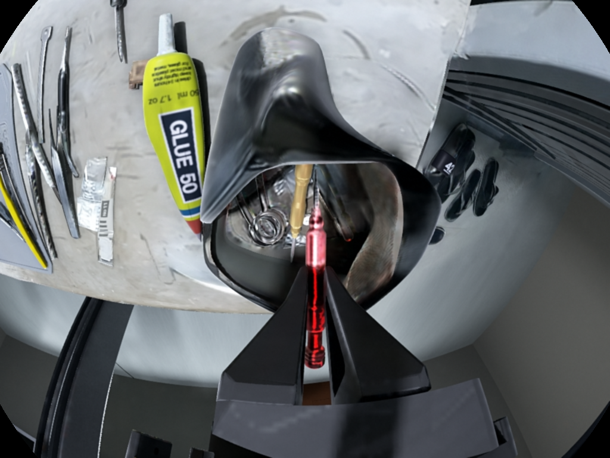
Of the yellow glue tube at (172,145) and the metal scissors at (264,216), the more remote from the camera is the metal scissors.
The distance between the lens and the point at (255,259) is 8 inches.
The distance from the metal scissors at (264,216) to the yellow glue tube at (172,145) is 3 inches.
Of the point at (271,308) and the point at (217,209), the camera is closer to the point at (217,209).
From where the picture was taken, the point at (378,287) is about 5 inches away.
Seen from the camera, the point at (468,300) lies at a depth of 59 inches.
